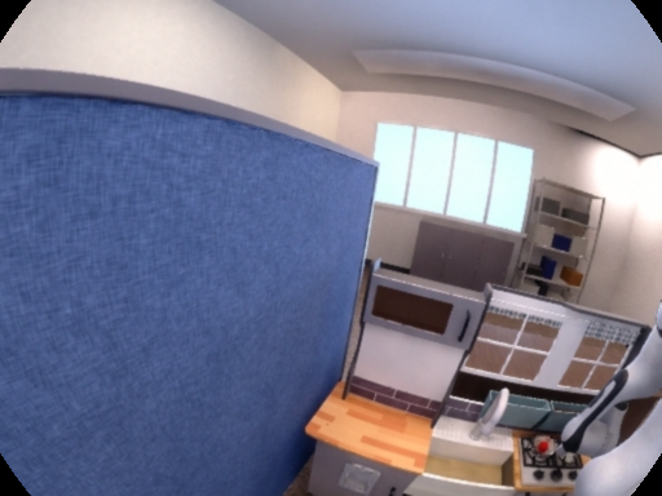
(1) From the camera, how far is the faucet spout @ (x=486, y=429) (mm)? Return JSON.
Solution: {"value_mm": 542}
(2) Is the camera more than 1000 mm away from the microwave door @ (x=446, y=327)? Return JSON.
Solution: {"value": false}
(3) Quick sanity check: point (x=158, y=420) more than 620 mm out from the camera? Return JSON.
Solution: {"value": false}
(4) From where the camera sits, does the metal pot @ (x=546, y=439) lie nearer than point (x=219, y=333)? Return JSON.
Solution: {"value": false}
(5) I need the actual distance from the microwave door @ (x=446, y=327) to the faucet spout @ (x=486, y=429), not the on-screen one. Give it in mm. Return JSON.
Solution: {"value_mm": 340}
